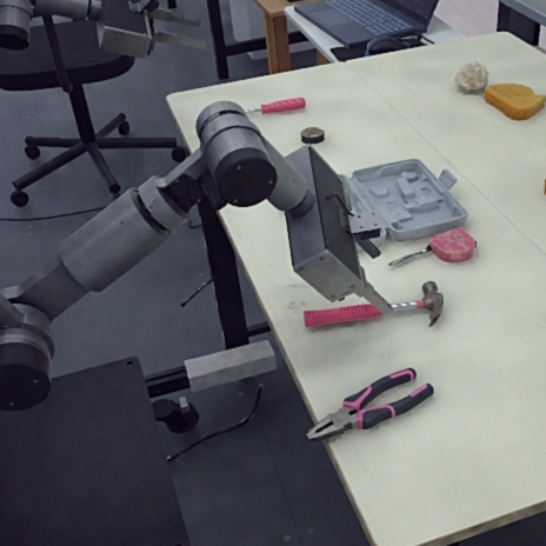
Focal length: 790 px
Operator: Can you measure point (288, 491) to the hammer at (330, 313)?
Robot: Roughly 0.82 metres
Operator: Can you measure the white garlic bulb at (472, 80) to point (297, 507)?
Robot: Roughly 0.94 metres
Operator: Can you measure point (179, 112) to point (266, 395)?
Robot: Roughly 0.73 metres
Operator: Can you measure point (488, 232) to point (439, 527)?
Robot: Roughly 0.53 metres
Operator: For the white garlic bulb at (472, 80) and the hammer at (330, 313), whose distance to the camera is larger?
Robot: The white garlic bulb
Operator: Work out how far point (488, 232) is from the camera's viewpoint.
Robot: Roughly 1.14 metres
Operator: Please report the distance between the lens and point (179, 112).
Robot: Roughly 1.59 metres
